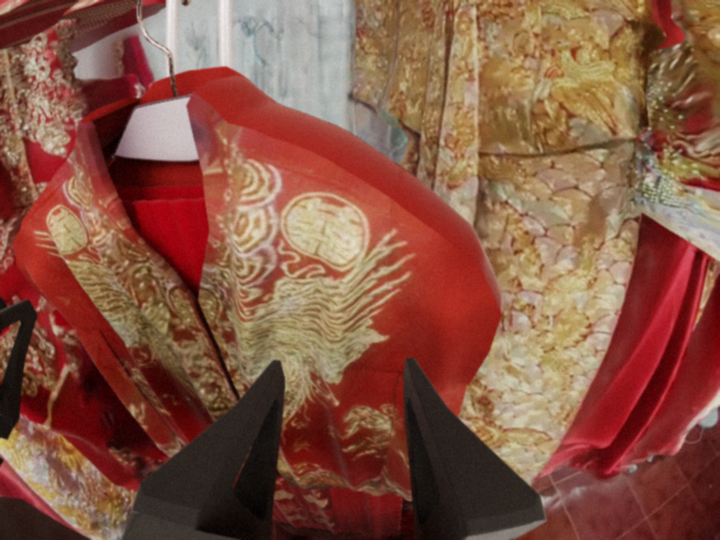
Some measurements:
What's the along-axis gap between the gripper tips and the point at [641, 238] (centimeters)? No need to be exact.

Roughly 15 centimeters.

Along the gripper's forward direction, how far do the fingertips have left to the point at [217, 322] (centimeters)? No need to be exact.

Roughly 9 centimeters.

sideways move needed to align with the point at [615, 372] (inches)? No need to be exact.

Right: 12 inches.

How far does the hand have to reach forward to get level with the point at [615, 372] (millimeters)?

Roughly 94 millimeters.

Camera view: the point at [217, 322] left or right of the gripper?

Left.

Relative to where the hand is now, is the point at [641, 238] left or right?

Right.

